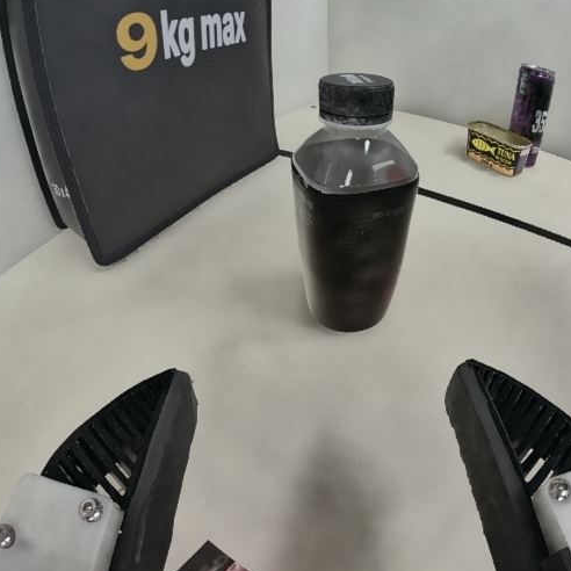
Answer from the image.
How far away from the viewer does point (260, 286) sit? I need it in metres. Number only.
0.290
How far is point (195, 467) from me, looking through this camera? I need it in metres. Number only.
0.185
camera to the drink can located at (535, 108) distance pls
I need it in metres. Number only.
0.352
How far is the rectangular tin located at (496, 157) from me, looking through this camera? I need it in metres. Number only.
0.399
